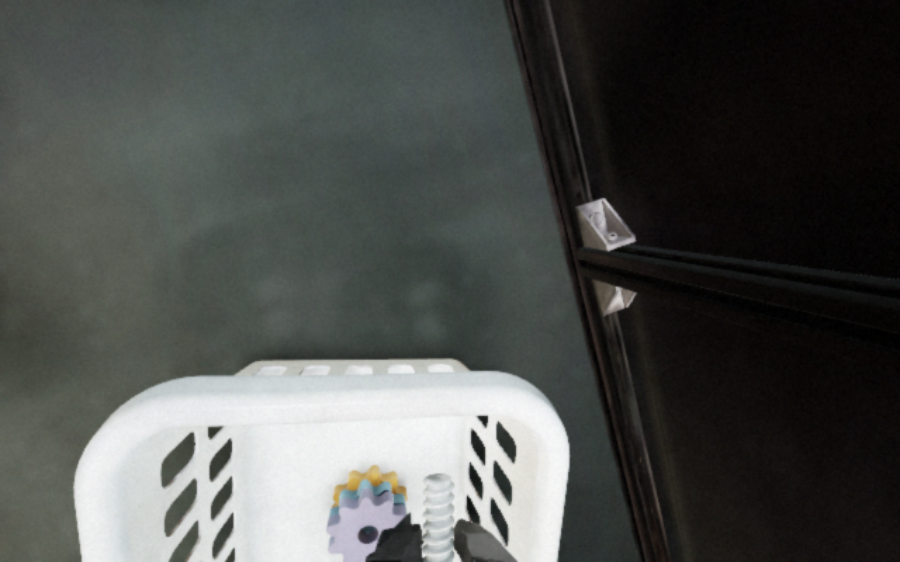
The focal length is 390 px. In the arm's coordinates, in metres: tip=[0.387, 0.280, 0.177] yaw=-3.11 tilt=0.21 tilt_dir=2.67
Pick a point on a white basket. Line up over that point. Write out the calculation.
White basket: pixel (307, 450)
Where the gripper would land: (410, 384)
Gap right in the picture ~ -0.072 m
Gap up in the picture ~ -0.042 m
Picture right, in the arm's axes = (cos(yaw), sin(yaw)) = (cos(-3.11), sin(-3.11)) = (-1.000, -0.032)
Picture up, in the arm's axes = (-sin(yaw), cos(yaw)) = (0.032, -1.000)
Move = gap right * picture right + gap up * picture up = -0.072 * (-1.000, -0.032) + (-0.042) * (0.032, -1.000) = (0.071, 0.044) m
New position = tip + move = (0.387, 0.280) + (0.071, 0.044) = (0.458, 0.324) m
Distance to move = sqrt(0.071**2 + 0.044**2) = 0.084 m
Lined up to begin with (within 0.02 m)? 0.084 >= 0.02, so no
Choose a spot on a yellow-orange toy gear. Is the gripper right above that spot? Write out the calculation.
Yellow-orange toy gear: pixel (355, 481)
Where the gripper would land: (410, 384)
Gap right in the picture ~ -0.040 m
Gap up in the picture ~ -0.063 m
Picture right, in the arm's axes = (cos(yaw), sin(yaw)) = (cos(-3.11), sin(-3.11)) = (-1.000, -0.032)
Picture up, in the arm's axes = (-sin(yaw), cos(yaw)) = (0.032, -1.000)
Move = gap right * picture right + gap up * picture up = -0.040 * (-1.000, -0.032) + (-0.063) * (0.032, -1.000) = (0.038, 0.064) m
New position = tip + move = (0.387, 0.280) + (0.038, 0.064) = (0.425, 0.344) m
Distance to move = sqrt(0.038**2 + 0.064**2) = 0.074 m
Lined up (within 0.02 m)? 0.074 >= 0.02, so no
